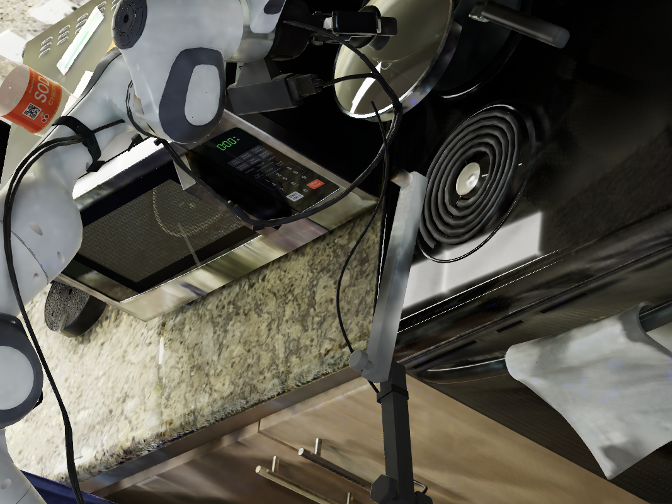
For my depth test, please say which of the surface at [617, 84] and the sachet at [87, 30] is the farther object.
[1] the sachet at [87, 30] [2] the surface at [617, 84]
[1]
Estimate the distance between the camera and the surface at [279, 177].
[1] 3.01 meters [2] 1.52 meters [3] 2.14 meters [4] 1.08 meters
[1]
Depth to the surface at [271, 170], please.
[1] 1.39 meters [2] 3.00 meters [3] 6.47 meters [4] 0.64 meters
[2]
